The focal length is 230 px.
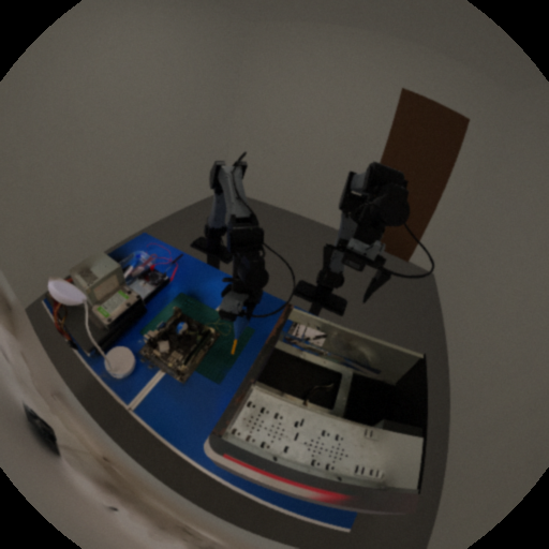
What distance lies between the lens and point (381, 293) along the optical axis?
2144mm

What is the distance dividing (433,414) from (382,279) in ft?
5.188

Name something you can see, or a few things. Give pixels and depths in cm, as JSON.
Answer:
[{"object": "green label hard drive", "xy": [117, 305], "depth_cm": 57.8}, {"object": "white desk lamp", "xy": [71, 295], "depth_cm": 37.2}, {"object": "analog multimeter", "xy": [153, 284], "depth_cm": 73.9}, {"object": "grey power supply", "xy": [94, 276], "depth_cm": 56.4}, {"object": "grey open computer case", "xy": [364, 420], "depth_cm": 50.1}, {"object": "motherboard", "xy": [177, 338], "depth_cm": 59.5}]

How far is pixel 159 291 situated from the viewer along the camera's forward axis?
75.0 centimetres

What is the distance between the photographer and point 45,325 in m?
1.125

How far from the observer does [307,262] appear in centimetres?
231.7

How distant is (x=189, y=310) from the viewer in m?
0.718

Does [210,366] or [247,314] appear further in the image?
[210,366]

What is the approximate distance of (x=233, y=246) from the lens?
53.3cm

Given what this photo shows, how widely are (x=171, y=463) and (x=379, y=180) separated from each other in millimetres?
1404

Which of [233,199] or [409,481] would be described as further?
[233,199]

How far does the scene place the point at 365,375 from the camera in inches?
24.00

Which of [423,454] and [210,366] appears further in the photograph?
[210,366]

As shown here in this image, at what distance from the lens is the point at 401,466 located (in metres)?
0.277

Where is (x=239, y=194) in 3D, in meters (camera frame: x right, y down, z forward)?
(-0.089, -0.204, 0.562)

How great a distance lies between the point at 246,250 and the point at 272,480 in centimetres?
48.0

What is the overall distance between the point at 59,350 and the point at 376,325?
2480mm

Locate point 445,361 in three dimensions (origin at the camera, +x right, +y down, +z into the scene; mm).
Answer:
(1526, 780, 1562)
